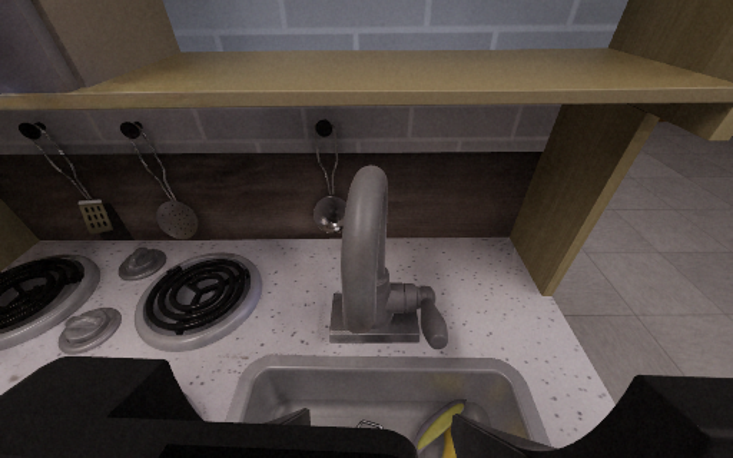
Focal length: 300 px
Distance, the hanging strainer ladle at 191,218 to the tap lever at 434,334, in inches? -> 13.2 in
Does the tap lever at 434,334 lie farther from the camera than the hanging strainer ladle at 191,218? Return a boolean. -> false
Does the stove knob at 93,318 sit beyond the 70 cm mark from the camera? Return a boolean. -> false
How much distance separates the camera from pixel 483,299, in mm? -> 347 mm
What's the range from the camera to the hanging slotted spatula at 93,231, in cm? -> 39.2 cm
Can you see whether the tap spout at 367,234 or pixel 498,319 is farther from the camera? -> pixel 498,319
